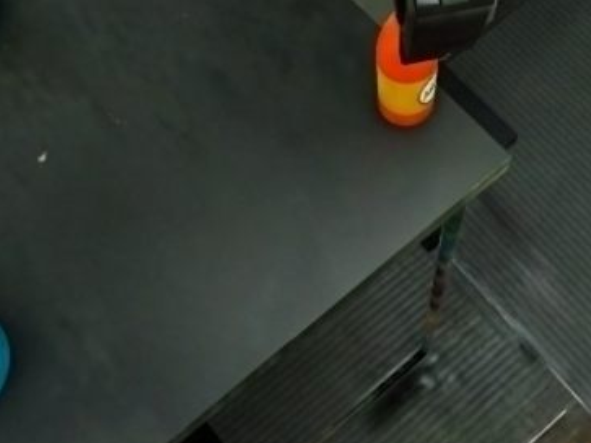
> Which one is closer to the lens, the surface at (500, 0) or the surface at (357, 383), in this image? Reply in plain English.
It's the surface at (357, 383).
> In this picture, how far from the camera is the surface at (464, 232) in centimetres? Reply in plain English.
119.2 cm or so.
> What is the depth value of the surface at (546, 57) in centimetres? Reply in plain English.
About 127.9 cm.
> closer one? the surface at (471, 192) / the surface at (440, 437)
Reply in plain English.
The surface at (471, 192) is closer to the camera.
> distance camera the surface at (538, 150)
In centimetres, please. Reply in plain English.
122.4 cm from the camera.
